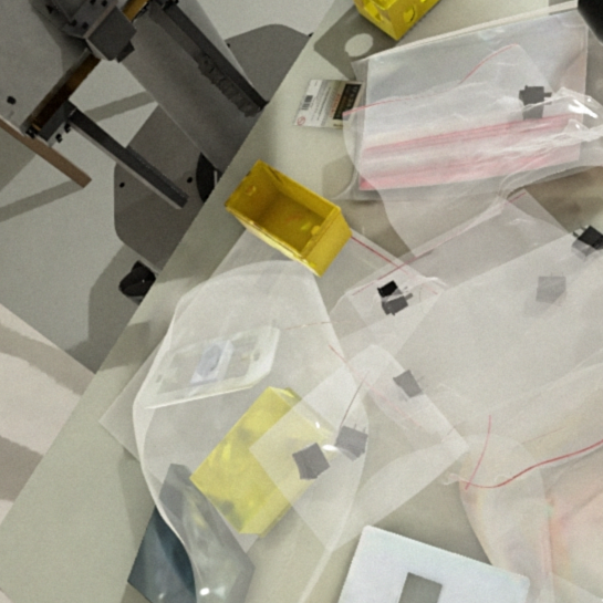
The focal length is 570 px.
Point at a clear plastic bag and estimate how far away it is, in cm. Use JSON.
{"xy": [395, 147], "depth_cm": 42.2}
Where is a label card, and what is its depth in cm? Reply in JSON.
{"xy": [325, 102], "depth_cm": 47.9}
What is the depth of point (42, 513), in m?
0.456
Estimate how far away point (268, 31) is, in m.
1.104
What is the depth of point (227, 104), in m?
0.820
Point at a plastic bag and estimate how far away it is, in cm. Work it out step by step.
Pixel: (326, 472)
Opposite edges: (296, 411), (383, 511)
Span in pixels = √((383 − 296)² + (511 − 411)²) = 133 px
Real span ≈ 8.4 cm
Depth = focal length × real span ÷ span in pixels = 570 × 8.4 ÷ 133 = 36.0 cm
